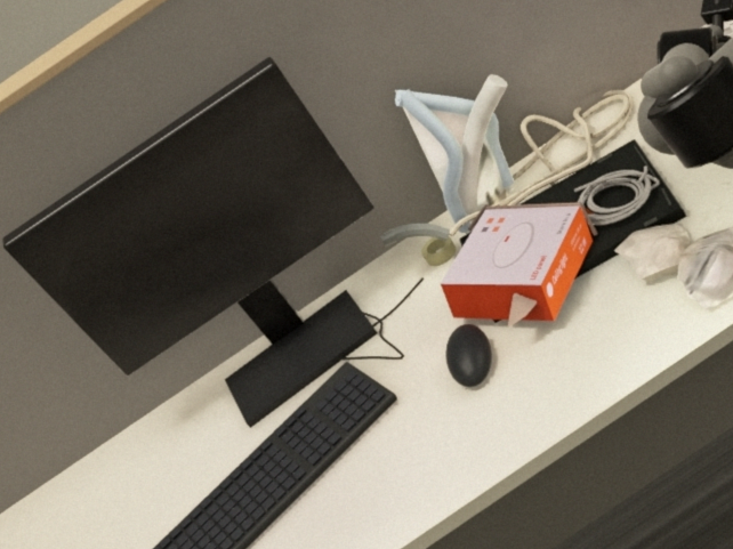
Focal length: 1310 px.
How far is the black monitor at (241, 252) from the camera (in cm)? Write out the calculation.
Actual span: about 43.8 cm
Opposite edges: (101, 349), (353, 176)
Apparent span = sqrt((353 - 101)^2 + (349 - 176)^2) = 306 px
Depth = focal length * actual span / apparent span = 1310 * 43.8 / 306 = 187.5 cm
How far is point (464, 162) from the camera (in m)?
1.905
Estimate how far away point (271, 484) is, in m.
1.768
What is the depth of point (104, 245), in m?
1.792
